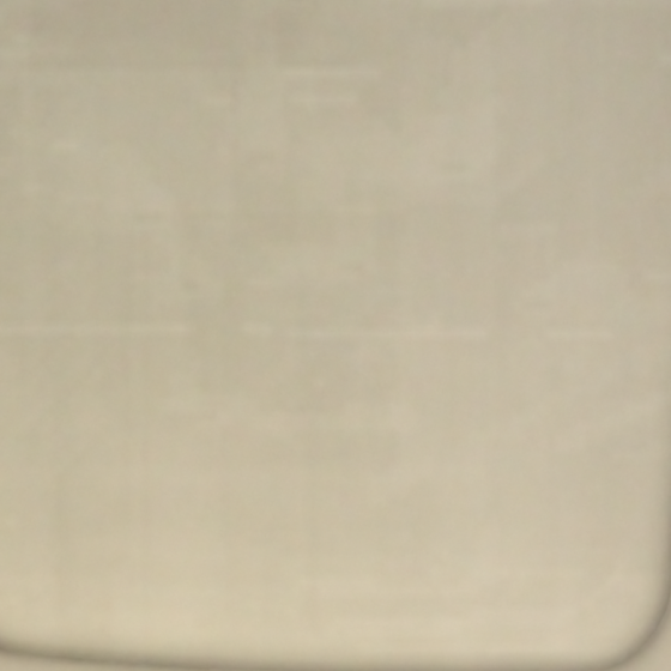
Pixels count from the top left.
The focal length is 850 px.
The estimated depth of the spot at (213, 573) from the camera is 230 mm.
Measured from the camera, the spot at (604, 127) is 227 mm away.
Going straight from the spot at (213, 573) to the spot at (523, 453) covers 91 mm.
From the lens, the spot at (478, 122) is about 226 mm away.
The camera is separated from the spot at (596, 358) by 230 mm.
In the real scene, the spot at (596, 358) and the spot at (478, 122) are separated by 70 mm, point to point.
